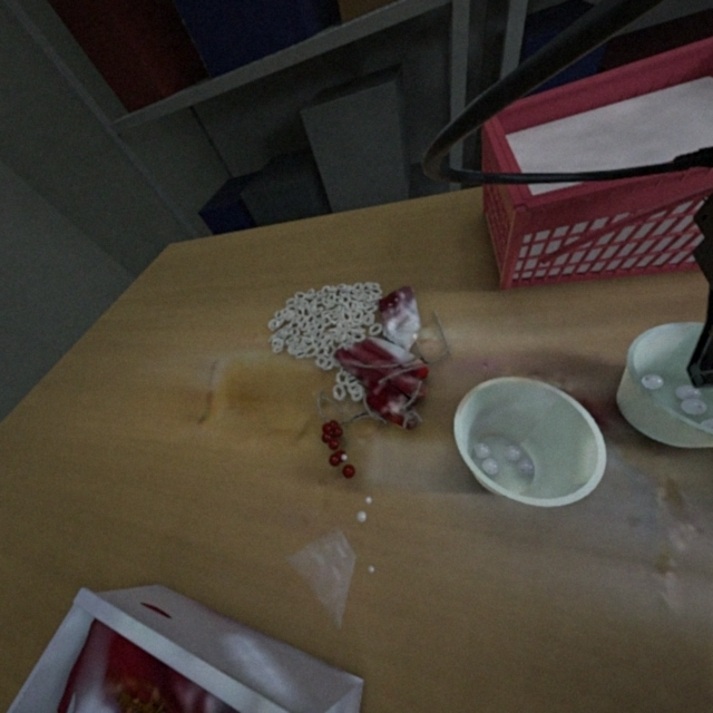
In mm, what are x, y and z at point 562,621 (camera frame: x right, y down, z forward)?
(121, 155, 155)

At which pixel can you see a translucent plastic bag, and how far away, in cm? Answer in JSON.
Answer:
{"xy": [334, 559], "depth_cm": 19.3}

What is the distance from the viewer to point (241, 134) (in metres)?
1.12

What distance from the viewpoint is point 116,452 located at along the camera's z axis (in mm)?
318

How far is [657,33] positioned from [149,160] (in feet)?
6.14

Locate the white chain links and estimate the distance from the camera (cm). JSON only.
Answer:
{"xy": [311, 306], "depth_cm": 37.2}

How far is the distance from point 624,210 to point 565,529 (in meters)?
0.23

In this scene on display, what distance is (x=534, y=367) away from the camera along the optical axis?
0.805 ft

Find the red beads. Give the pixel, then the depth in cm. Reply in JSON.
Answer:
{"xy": [328, 439], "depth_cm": 23.5}

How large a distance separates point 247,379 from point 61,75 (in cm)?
107.2

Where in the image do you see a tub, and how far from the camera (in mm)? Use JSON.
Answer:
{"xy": [569, 448], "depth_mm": 161}

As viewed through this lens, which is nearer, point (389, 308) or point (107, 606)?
point (107, 606)

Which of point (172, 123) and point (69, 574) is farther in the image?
point (172, 123)

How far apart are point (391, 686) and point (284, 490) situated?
0.463ft

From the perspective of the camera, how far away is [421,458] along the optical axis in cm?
22.5

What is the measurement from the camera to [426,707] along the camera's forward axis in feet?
0.49

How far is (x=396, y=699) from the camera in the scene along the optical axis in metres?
0.15

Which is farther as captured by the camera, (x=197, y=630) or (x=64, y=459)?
(x=64, y=459)

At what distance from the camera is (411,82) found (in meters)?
0.91

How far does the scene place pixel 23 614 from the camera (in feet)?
0.78

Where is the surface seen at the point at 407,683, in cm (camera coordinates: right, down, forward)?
(3.0, 19.4, 15.6)
